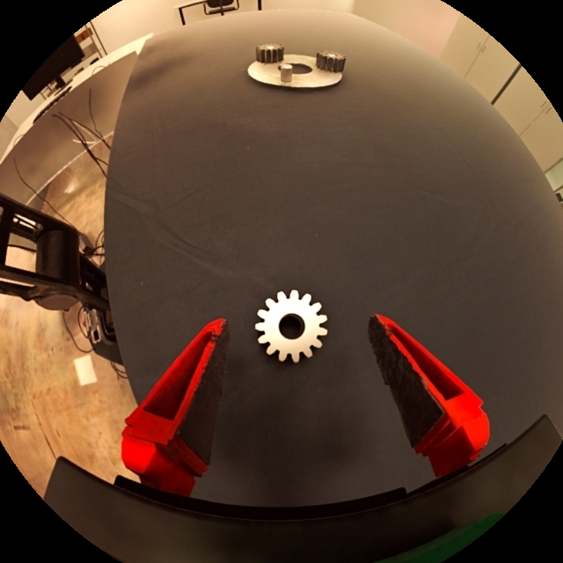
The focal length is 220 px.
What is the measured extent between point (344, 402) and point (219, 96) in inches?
13.98

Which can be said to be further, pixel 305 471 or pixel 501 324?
pixel 501 324

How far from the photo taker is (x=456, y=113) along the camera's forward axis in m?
0.226

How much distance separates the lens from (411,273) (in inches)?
6.30

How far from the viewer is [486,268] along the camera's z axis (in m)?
0.162

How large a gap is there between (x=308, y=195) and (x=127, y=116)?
30.9 centimetres

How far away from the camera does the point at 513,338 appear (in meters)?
0.146

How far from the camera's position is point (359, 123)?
0.649 ft

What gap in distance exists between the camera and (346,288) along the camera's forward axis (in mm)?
157

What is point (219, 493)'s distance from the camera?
119 mm

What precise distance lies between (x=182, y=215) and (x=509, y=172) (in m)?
0.493

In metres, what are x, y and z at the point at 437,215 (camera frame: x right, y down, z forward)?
(0.152, -0.064, 0.173)

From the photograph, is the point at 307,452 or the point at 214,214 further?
the point at 214,214

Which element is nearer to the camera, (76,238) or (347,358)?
(347,358)

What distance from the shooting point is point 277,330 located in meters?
0.125

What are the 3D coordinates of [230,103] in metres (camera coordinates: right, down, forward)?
(-0.062, -0.216, 0.205)

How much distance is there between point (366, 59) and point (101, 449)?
2131 mm
